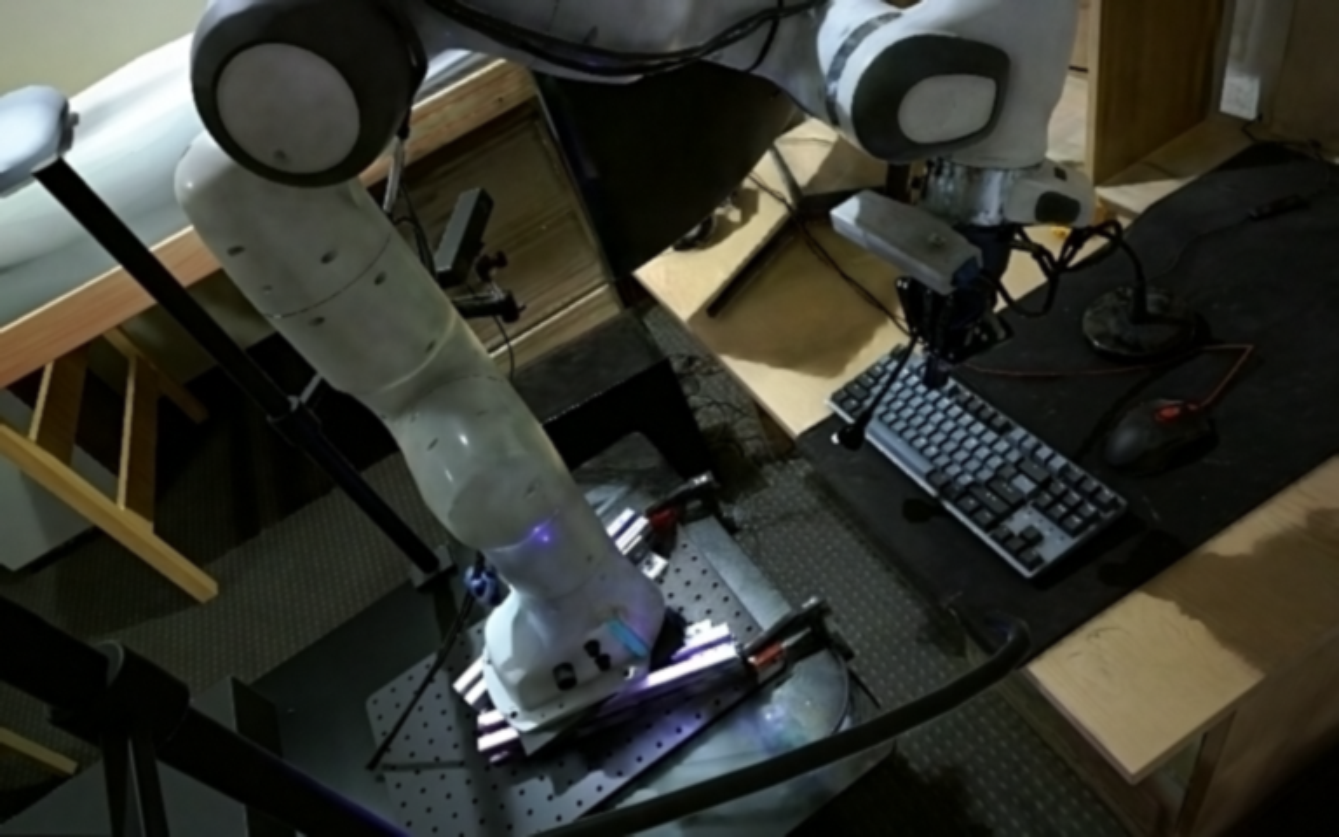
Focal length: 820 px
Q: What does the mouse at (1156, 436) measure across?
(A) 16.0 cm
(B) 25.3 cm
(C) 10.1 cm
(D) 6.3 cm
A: D
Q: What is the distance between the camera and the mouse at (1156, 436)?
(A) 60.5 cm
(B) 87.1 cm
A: B
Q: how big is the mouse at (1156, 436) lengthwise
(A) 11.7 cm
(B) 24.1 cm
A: A
